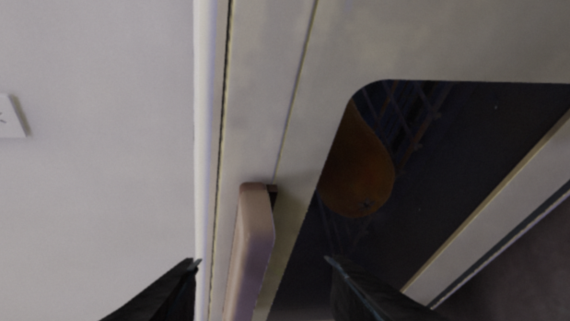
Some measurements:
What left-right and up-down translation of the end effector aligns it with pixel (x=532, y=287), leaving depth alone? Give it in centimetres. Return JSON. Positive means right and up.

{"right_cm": 17.1, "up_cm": -7.1}

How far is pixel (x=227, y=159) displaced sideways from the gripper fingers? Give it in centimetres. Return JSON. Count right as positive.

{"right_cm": -1.2}

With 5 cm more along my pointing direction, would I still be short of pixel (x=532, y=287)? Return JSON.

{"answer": true}

